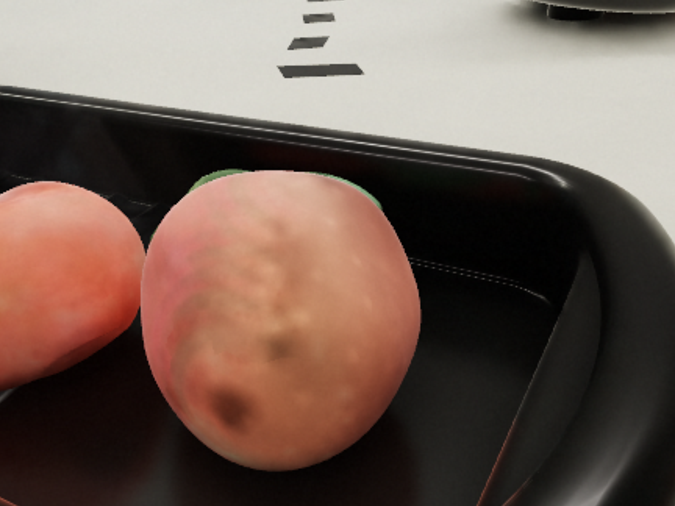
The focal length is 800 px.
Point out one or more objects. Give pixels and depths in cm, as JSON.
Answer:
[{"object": "red toy fruit", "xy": [13, 299], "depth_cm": 14.5}]

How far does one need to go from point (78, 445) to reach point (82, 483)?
0.033 feet

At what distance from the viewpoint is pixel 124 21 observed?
0.46 m

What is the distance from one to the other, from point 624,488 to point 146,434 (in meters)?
0.09

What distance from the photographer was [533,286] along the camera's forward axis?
0.20m

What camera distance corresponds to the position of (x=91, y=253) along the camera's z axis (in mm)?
154

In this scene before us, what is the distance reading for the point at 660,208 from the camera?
0.775 feet

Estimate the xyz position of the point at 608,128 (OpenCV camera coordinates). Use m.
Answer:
(0.094, -0.044, 0.289)

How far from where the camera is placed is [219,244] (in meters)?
0.13

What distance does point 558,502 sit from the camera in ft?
0.33

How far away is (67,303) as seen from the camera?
0.15 metres

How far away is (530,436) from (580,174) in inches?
3.15

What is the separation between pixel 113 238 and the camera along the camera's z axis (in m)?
0.16

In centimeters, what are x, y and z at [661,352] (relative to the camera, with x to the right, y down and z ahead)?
(4.9, 1.5, 12.7)

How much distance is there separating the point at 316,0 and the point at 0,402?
0.37 m

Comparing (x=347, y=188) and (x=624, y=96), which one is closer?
(x=347, y=188)

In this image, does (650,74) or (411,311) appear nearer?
(411,311)
